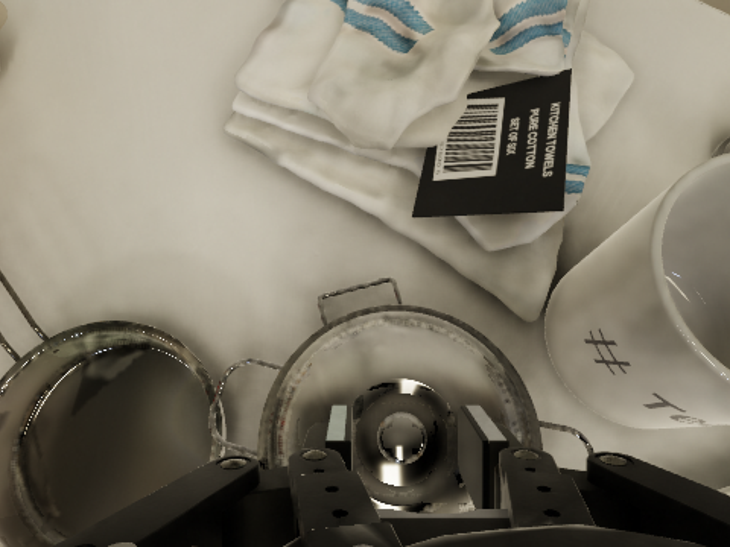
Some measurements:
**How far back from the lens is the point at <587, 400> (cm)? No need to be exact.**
about 22 cm

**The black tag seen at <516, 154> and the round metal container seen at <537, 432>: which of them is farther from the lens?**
the black tag

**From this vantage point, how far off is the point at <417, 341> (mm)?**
about 186 mm

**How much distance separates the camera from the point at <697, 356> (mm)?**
about 141 mm

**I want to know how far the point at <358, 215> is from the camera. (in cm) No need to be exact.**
about 26 cm

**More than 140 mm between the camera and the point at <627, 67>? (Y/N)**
Y

